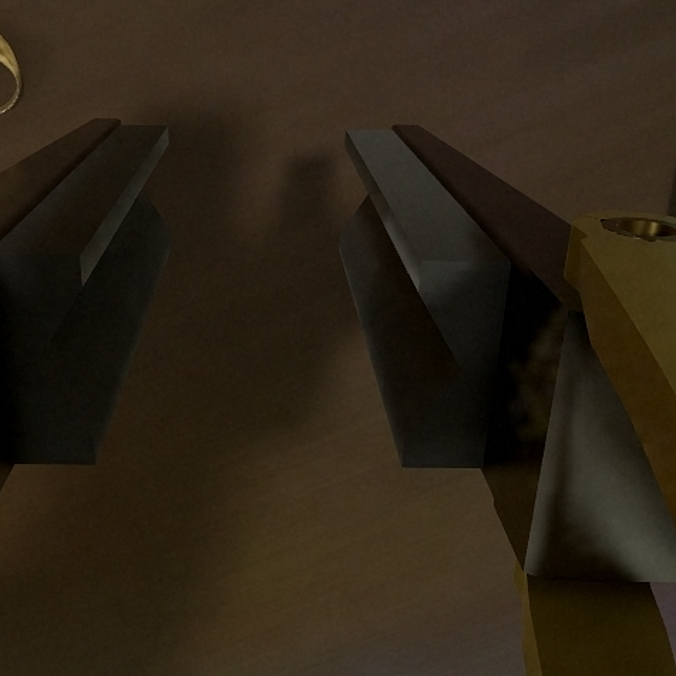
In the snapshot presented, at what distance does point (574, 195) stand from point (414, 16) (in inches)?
3.11

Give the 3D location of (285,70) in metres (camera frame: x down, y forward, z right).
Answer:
(-0.068, 0.205, -0.014)

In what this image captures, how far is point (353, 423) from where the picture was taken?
287 millimetres

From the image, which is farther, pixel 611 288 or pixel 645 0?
pixel 645 0

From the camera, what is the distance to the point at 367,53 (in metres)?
0.21

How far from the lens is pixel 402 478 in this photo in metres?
0.31

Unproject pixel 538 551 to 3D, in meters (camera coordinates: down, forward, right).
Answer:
(0.016, 0.064, 0.015)

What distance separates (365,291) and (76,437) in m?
0.05

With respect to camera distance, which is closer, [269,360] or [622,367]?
[622,367]

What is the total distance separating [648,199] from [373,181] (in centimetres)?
18.8

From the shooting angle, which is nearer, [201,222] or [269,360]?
[201,222]

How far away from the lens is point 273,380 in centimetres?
26.6

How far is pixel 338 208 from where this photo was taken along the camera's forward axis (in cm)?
23.3

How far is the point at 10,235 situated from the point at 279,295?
178 millimetres

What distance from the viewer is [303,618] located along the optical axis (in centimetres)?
35.0

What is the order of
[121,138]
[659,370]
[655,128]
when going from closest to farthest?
[659,370] < [121,138] < [655,128]

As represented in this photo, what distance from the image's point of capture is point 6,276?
65 mm

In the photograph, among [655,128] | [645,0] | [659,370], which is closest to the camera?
[659,370]

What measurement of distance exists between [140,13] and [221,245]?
0.07 metres

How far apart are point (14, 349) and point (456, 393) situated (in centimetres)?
3.9

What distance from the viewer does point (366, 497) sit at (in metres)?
0.31

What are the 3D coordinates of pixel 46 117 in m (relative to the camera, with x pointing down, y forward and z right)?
(-0.055, 0.197, -0.073)

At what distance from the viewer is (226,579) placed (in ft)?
1.06
